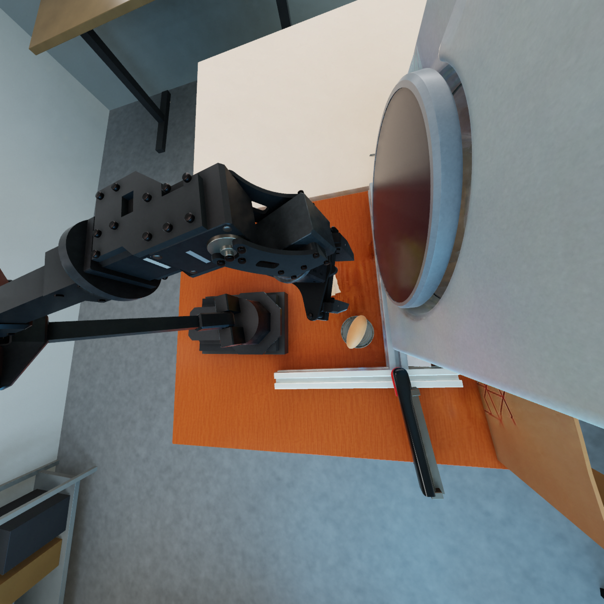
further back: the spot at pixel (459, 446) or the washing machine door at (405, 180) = the spot at pixel (459, 446)
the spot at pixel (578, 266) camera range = 8.0 cm
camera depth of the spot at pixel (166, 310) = 151.1 cm
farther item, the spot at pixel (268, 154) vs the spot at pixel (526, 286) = the spot at pixel (268, 154)
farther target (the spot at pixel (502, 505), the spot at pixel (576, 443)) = the spot at pixel (502, 505)
